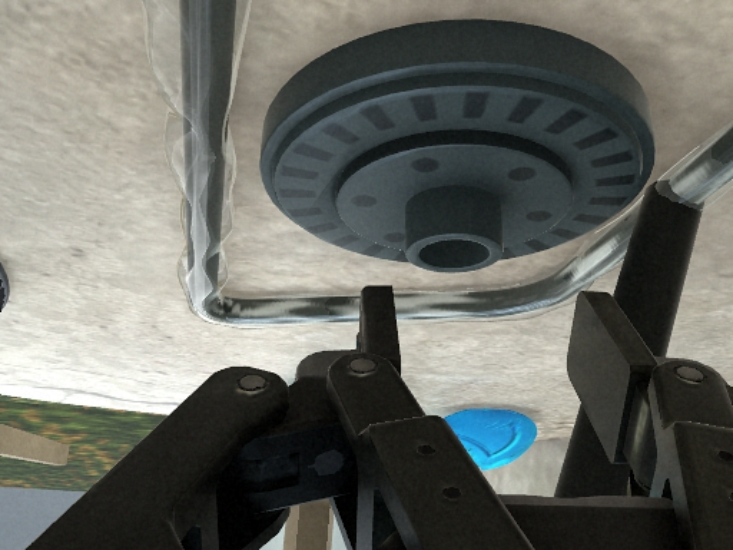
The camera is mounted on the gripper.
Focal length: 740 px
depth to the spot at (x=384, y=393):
11.6 centimetres
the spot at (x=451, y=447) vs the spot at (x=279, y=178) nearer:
the spot at (x=451, y=447)
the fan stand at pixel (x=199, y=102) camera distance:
19.2 centimetres
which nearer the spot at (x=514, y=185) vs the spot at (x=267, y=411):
the spot at (x=267, y=411)
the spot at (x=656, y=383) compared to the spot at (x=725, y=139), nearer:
the spot at (x=656, y=383)
